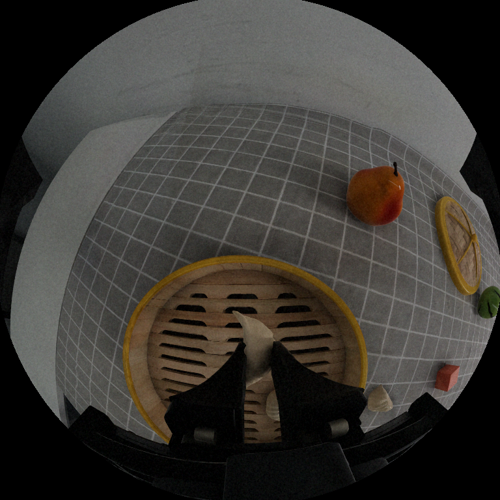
Is the orange red pear leftward or rightward of the gripper?
A. right
B. left
=> A
Work out how far the gripper fingertips are from the bamboo steamer located at (221, 277).
A. 15.4 inches
B. 5.5 inches
C. 3.3 inches
D. 9.2 inches
=> C
Does pointing the jaws straight at the dumpling located at (381, 398) require an upward or a downward shift in the gripper camera image?
A. down
B. up
=> A
